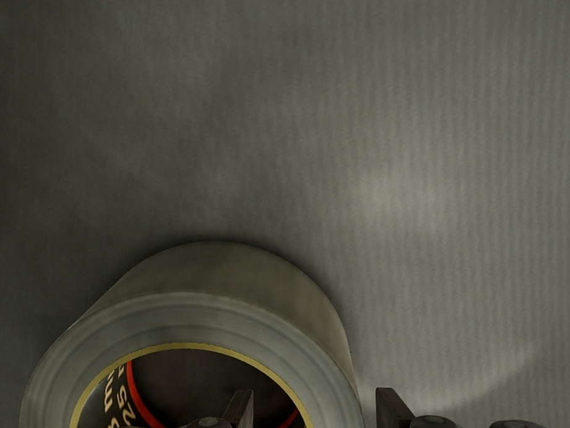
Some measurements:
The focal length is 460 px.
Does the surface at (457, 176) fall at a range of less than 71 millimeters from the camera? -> nope
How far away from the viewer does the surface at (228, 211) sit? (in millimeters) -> 180
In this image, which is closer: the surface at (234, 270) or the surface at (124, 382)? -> surface at (234, 270)
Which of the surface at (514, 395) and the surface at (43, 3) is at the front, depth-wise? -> surface at (43, 3)
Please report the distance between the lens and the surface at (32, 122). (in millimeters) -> 175
